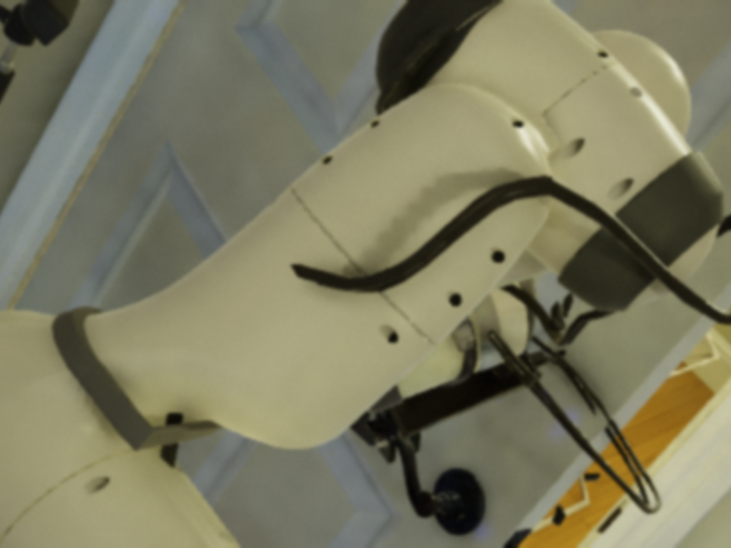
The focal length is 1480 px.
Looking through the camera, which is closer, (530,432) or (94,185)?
(530,432)

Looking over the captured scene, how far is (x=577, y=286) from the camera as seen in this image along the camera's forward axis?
79.3cm

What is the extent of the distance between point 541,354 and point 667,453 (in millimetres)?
300

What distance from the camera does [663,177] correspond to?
764 millimetres

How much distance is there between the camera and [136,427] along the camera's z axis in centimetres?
69.4

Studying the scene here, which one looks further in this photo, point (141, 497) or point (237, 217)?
point (237, 217)

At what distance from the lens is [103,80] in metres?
1.907

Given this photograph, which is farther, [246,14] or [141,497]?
[246,14]

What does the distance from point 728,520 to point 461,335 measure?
1.600ft

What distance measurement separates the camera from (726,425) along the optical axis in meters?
1.452

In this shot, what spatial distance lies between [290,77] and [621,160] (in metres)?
0.956

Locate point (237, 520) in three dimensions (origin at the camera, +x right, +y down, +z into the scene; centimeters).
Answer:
(-14.6, 28.1, 168.2)

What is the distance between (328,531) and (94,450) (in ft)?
2.866

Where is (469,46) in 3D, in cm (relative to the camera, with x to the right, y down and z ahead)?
(5.4, -11.9, 77.5)

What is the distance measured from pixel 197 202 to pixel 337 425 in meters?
1.090

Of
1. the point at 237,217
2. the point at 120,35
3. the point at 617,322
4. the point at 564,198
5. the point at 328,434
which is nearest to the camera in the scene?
the point at 564,198

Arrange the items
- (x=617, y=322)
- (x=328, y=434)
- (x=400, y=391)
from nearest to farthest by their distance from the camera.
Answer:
(x=328, y=434) → (x=400, y=391) → (x=617, y=322)

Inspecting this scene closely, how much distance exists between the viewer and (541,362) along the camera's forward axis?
1.316 metres

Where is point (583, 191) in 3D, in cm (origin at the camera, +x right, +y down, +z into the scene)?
(11.3, -4.3, 76.6)

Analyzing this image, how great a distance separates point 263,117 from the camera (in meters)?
1.693

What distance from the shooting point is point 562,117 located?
2.520ft

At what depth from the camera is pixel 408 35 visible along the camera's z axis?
31.09 inches

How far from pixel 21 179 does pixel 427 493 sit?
2.851 ft
